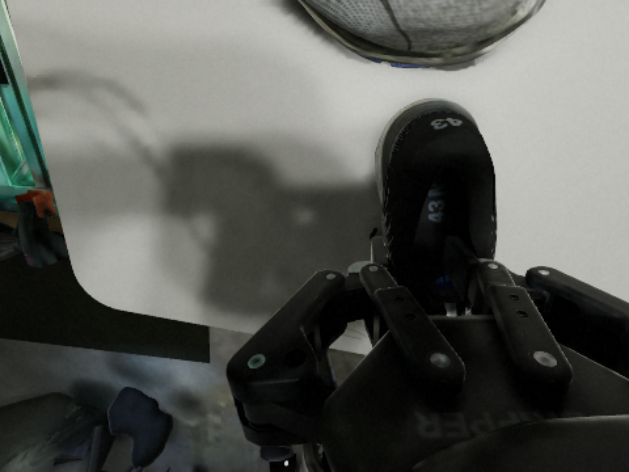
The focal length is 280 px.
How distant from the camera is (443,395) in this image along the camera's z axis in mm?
60

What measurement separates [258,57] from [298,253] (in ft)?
0.580

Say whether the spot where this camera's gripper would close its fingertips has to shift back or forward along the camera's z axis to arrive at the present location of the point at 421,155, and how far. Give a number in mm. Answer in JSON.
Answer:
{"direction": "back", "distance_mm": 22}

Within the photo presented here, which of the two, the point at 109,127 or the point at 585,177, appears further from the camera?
the point at 109,127

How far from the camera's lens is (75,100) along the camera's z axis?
0.283 m

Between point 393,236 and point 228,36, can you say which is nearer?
point 393,236

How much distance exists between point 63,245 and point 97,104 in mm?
295

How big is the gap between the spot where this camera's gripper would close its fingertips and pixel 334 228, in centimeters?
12.2

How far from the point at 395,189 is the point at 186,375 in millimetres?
1954

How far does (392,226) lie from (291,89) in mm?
147

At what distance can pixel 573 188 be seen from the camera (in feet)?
0.695

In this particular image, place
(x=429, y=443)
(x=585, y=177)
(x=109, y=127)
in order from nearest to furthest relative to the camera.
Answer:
(x=429, y=443) → (x=585, y=177) → (x=109, y=127)

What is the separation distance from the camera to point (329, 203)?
0.877ft

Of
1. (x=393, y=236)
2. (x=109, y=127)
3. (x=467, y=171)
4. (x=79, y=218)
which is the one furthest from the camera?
(x=79, y=218)

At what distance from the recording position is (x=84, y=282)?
14.47 inches

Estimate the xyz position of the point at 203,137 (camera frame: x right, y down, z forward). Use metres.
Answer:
(-0.095, -0.089, 0.270)

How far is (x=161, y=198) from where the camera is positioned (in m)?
0.303

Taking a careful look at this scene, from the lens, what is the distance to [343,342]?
328 mm

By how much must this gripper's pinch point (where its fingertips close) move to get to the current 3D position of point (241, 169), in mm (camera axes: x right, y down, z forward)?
(-125, -71, 113)

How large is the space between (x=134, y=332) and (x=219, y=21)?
1.826 meters

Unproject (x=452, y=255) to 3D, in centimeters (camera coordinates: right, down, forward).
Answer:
(7.7, 1.1, 14.1)

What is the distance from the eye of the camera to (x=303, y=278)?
0.305 metres

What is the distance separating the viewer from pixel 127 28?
0.250 m

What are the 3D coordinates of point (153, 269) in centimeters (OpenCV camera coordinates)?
(-17.1, 3.8, 34.0)

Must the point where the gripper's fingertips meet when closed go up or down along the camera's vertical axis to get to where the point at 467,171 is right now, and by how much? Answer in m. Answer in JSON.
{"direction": "up", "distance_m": 0.044}

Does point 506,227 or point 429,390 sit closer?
point 429,390

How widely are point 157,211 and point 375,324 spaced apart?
279mm
